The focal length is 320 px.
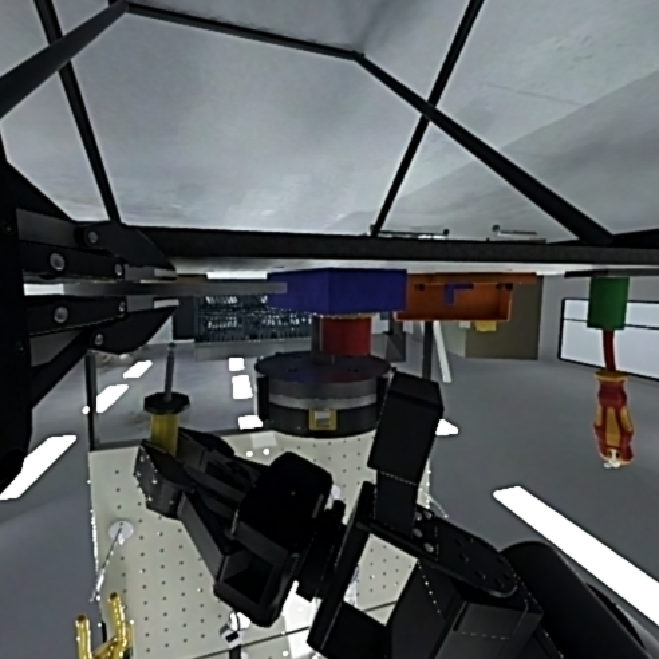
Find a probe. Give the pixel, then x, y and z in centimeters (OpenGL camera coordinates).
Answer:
(165, 414), at (-11.5, -5.7, -21.7)

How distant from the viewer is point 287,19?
2.635 ft

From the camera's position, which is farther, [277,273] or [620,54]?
[620,54]

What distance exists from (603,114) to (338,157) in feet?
3.759

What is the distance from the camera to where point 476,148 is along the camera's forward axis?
51.1 cm

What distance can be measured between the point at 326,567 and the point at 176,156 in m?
1.984

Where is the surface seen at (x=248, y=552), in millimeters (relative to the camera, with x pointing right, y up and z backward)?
(-48, -127, -186)

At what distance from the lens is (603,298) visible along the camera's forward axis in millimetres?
344

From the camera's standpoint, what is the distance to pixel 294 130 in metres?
1.398

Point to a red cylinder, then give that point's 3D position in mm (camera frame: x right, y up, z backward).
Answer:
(351,335), at (18, -3, -296)

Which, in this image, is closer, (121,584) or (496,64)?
(121,584)

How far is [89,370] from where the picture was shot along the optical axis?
457 millimetres

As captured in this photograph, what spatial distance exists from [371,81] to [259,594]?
1.353 m

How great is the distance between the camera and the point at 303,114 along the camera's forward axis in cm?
126.7

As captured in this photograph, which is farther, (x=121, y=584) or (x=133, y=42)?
(x=133, y=42)

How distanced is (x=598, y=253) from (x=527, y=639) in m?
0.266

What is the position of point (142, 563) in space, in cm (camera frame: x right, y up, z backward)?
(-30.8, -37.7, -51.6)

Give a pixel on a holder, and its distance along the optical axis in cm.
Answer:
(616, 283), 33.6 cm

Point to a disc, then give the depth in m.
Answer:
(103, 289), 0.135 m

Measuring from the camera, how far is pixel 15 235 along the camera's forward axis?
62mm

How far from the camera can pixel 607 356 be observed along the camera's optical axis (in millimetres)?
358
